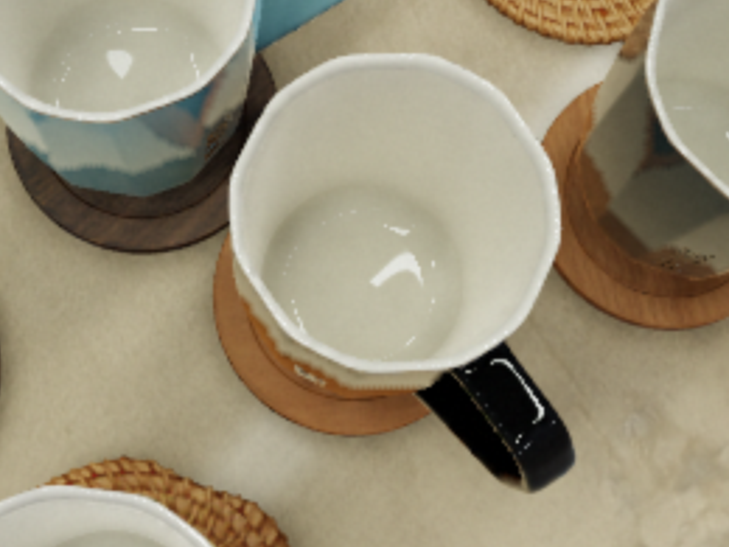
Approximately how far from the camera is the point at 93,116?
0.343 m

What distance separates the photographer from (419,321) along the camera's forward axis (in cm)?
44.8

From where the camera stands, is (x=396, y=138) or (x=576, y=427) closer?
(x=396, y=138)

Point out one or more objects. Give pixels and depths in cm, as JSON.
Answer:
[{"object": "black cup", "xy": [399, 251], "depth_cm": 45.2}, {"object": "gray cup", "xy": [693, 161], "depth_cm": 35.4}, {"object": "light blue cup", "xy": [147, 71], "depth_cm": 45.6}]

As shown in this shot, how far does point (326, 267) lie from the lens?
448 millimetres

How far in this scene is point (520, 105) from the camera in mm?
481

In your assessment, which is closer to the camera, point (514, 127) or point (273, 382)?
point (514, 127)

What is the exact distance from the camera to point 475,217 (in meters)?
0.417

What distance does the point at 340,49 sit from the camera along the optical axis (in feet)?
1.572

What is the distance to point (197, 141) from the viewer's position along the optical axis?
388 millimetres

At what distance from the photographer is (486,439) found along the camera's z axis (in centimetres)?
39.3

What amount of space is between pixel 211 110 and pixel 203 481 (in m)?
0.133

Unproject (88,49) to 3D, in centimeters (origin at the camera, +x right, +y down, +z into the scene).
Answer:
(-9.1, -7.4, 45.6)

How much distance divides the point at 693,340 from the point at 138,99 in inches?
7.99

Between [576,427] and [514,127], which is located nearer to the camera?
[514,127]

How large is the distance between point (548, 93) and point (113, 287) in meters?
0.164

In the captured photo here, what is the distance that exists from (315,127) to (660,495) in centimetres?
17.4

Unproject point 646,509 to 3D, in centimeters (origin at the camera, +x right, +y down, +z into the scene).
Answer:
(9.2, 7.7, 45.7)
